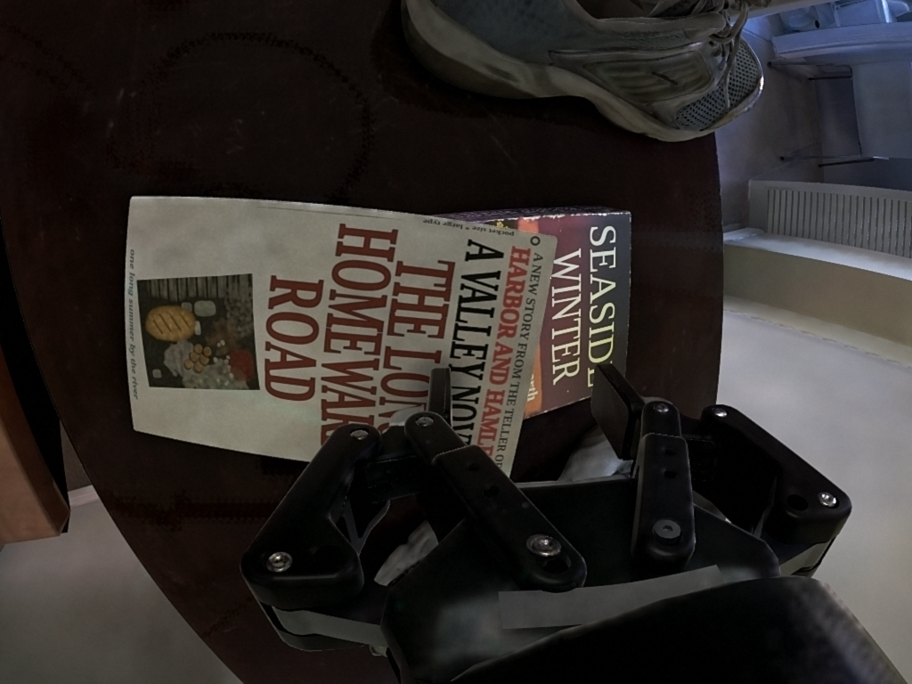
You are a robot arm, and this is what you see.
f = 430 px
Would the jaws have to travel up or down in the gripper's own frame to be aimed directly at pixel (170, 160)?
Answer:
Up
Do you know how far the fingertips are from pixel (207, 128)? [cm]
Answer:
18.4 cm
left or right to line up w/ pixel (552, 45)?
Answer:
Right
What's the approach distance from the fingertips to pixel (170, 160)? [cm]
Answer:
2.2 cm
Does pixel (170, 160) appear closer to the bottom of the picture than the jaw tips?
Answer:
No
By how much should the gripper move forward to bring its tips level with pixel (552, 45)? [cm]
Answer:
2.8 cm
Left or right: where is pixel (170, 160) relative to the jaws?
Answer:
Left
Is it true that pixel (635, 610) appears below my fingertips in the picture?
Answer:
Yes
